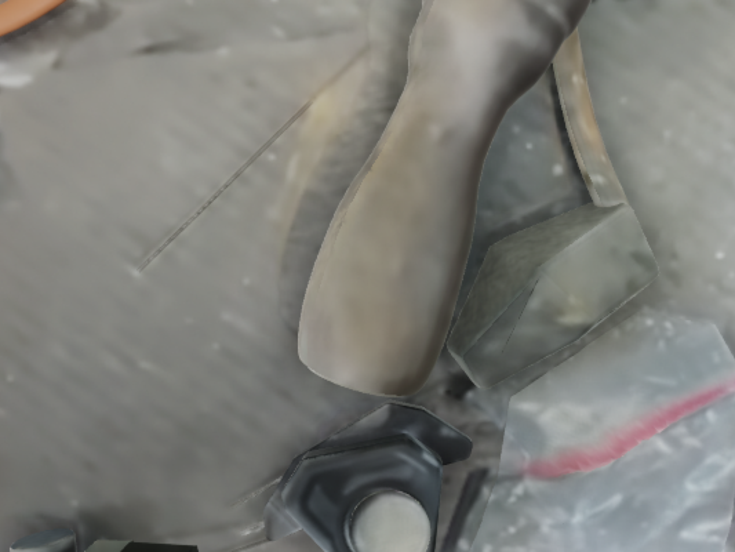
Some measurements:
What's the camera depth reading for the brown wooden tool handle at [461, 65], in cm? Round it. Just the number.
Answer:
9
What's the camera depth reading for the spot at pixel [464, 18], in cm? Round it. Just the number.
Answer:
9
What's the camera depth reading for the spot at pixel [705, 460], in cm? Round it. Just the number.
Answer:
12
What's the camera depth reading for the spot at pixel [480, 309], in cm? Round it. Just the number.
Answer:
11
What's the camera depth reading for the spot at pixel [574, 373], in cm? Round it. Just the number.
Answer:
12
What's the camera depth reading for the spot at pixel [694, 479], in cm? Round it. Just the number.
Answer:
12
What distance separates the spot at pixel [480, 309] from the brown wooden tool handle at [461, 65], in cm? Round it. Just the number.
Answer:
5
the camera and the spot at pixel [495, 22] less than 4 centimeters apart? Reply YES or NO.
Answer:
NO
